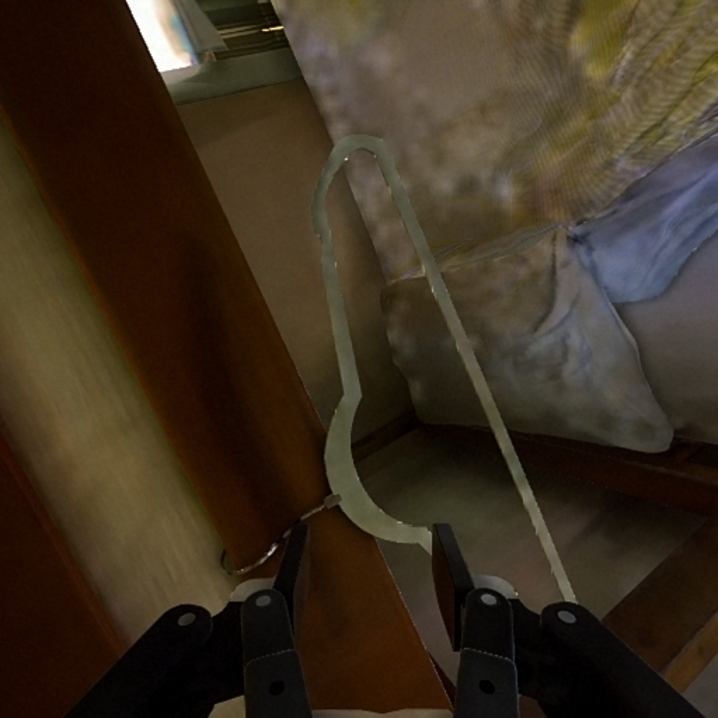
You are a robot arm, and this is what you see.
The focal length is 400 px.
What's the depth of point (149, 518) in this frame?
Roughly 10.7 inches
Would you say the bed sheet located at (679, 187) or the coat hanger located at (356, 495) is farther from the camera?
The bed sheet
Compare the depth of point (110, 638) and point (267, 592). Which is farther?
Point (110, 638)
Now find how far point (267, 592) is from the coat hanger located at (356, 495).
Roughly 7.2 inches
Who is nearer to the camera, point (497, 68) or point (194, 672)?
Point (194, 672)
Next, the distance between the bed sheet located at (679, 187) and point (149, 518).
Roughly 26.9 inches
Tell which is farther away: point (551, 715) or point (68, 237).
Point (68, 237)
